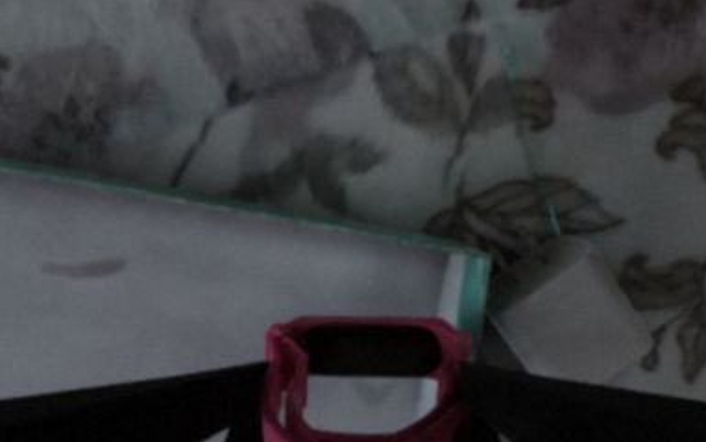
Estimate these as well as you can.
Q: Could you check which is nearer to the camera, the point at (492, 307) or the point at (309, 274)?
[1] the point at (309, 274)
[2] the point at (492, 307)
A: 2
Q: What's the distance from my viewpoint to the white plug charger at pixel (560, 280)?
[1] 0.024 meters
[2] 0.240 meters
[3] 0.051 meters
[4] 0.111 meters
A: 4
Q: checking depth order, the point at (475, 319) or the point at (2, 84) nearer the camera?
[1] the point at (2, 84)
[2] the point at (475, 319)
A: 2
